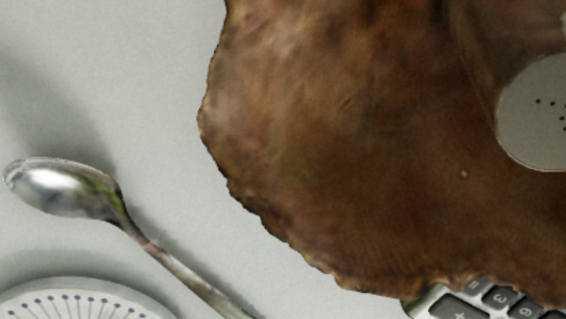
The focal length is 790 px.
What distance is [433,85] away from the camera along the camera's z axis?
0.267 metres

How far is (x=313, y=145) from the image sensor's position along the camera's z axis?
263mm

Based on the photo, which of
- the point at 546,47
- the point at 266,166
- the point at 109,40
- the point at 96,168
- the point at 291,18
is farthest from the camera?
the point at 96,168

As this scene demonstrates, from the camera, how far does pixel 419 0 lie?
0.253 meters

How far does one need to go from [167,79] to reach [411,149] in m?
0.092

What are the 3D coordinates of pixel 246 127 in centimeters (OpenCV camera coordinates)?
(-1.2, -1.0, 24.9)

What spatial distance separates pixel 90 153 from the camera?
1.016ft

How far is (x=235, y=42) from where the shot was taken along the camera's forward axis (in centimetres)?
22.8

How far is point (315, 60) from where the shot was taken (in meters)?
0.249

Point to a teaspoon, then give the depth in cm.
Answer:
(102, 196), 32.0 cm

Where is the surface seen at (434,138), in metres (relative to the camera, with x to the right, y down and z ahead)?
(0.053, -0.007, 0.272)

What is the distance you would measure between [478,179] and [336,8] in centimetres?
8.1

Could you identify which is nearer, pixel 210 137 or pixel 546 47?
pixel 546 47

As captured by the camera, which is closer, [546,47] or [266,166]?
[546,47]

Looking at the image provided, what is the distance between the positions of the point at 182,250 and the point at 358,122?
113 millimetres

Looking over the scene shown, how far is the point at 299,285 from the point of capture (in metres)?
0.350

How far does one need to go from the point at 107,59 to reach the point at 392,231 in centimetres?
11.9

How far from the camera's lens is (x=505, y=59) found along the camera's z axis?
0.187 m

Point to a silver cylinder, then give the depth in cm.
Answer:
(487, 14), 21.0 cm
